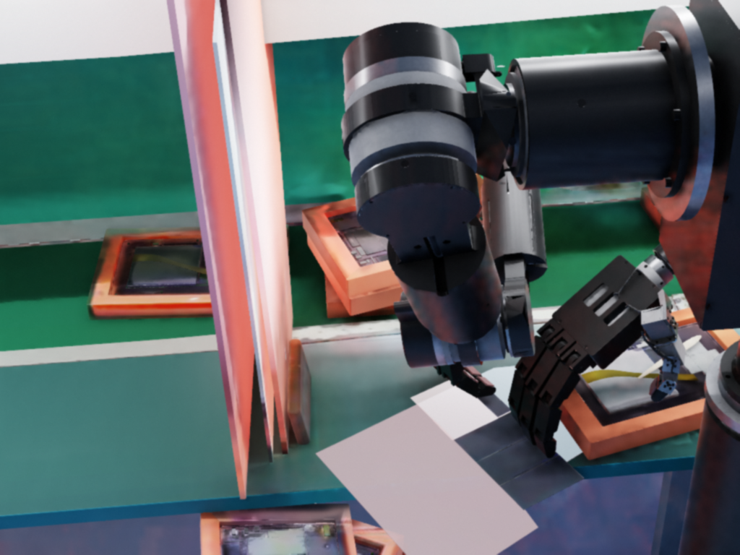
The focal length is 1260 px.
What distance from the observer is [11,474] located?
1.82 m

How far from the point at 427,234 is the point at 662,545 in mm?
1357

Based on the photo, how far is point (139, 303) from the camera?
2.08m

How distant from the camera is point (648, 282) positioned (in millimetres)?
1728

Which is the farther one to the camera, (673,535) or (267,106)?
(673,535)

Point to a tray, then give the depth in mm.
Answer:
(363, 276), 2006 mm

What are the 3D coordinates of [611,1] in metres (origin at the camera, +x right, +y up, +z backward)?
(0.328, 0.376, -1.721)

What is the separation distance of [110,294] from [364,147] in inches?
39.49

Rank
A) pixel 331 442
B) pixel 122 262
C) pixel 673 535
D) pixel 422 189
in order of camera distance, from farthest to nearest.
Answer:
pixel 673 535
pixel 122 262
pixel 331 442
pixel 422 189

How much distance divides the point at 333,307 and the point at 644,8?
2.280ft

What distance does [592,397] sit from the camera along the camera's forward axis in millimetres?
1881

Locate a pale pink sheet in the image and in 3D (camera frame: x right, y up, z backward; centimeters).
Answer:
[423,513], at (7.4, -32.4, -173.6)

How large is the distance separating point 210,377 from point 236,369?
0.825ft

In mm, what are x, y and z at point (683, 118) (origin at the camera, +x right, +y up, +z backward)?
(300, 152, -1208)

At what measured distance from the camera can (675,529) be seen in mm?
2397

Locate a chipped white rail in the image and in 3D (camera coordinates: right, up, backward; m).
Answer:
(91, 352), at (-0.447, -0.120, -2.029)

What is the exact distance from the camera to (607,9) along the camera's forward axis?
172.8cm

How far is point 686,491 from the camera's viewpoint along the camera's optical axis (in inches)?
91.96

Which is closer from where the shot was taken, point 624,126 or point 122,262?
point 624,126

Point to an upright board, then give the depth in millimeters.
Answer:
(271, 275), 1728 millimeters

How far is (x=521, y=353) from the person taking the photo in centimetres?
153.2
